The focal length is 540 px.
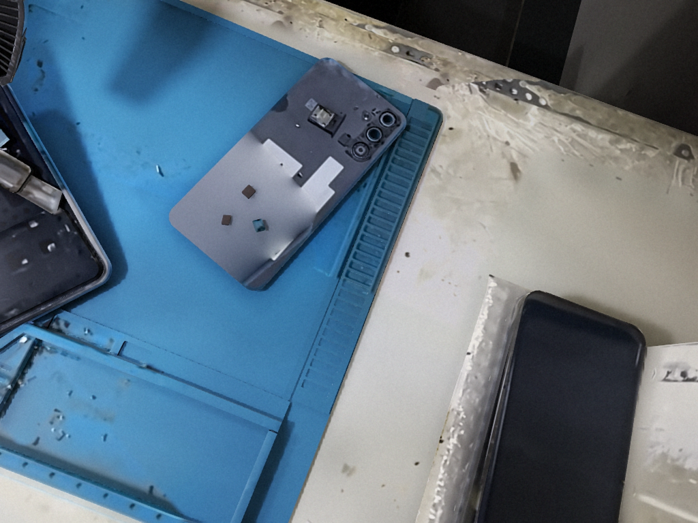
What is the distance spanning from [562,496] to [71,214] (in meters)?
0.308

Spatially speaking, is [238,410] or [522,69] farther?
[522,69]

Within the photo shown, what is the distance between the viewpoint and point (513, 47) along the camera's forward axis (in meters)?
1.257

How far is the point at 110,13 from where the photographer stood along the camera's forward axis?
34.7 centimetres

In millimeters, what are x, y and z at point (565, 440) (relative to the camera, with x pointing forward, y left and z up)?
(288, -116, -96)

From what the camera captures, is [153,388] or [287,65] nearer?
[153,388]

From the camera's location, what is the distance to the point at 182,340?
0.998 feet

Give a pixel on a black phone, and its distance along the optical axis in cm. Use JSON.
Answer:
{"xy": [575, 376], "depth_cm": 29.8}

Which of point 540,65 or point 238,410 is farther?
point 540,65

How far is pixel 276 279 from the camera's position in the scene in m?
0.318

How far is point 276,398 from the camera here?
301 mm

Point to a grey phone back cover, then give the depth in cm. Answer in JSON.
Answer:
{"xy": [297, 191], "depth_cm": 32.9}

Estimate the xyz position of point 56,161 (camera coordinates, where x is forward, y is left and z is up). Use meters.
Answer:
(0.321, 0.175, 0.060)

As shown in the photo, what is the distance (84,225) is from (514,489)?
272 mm

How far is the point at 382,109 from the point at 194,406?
0.215 meters

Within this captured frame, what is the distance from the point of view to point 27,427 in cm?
28.5

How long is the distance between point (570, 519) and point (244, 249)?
22.9 cm

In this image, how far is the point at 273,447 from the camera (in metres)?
0.296

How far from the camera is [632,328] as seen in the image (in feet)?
1.019
